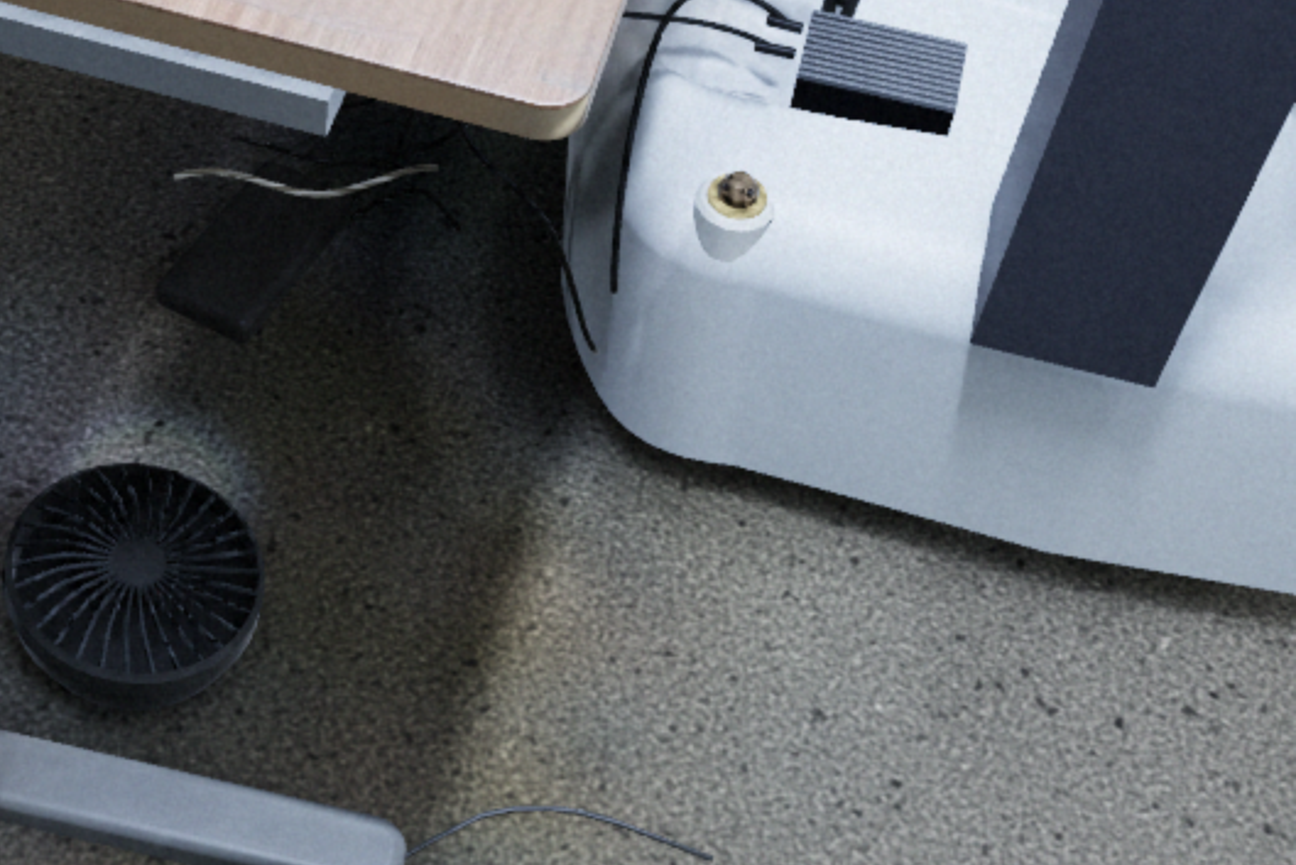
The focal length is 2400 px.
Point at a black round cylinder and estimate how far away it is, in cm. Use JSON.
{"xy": [158, 574], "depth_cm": 191.2}
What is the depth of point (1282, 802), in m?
1.988
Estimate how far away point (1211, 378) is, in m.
1.839
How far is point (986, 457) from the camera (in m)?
1.967
